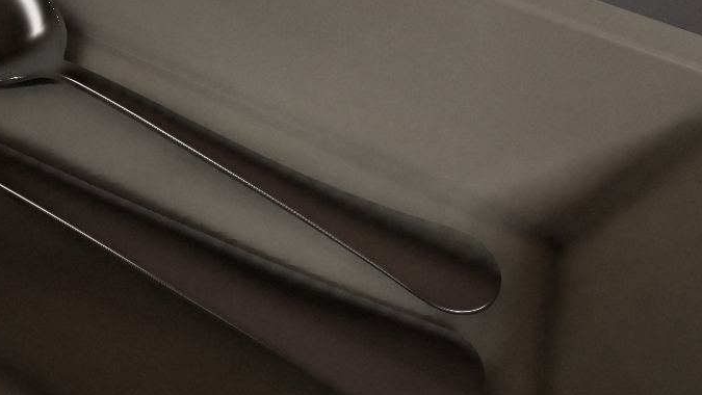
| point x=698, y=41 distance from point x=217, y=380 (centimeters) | 11.5 |
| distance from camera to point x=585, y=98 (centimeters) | 6.8 |
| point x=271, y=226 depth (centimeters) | 8.6 |
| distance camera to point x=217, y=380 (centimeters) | 6.6 |
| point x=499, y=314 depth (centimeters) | 7.5 |
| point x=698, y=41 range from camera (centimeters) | 6.3 |
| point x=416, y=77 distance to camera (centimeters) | 8.4 |
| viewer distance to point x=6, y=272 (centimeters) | 7.6 |
